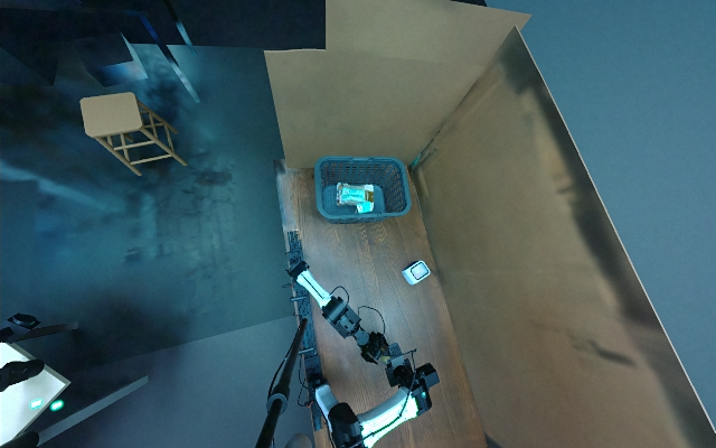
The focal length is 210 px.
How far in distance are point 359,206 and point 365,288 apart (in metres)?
0.437

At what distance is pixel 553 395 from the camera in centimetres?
69.3

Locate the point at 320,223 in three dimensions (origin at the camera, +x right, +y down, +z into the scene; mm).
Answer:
(-208, -3, 1169)

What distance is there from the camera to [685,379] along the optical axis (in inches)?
16.71

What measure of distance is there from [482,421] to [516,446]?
0.195 meters

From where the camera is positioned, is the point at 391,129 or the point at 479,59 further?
the point at 391,129

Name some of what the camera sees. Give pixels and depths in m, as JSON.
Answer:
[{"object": "grey plastic basket", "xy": [339, 217], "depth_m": 0.905}, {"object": "white box", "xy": [413, 274], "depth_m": 1.133}]

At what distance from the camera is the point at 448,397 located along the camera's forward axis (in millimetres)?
1072

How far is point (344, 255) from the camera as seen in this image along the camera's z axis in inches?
45.25

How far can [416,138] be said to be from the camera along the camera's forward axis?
1102mm

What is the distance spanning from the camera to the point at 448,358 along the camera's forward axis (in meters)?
1.120

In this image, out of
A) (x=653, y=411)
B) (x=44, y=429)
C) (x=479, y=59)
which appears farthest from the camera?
(x=44, y=429)

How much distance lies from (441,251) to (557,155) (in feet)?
2.266

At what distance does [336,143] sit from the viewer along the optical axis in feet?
3.450

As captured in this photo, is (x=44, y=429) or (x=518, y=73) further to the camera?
(x=44, y=429)

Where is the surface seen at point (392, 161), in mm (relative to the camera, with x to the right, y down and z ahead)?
(170, -309, 1049)

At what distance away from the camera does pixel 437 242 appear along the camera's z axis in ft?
3.901

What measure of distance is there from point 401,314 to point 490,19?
1.199m
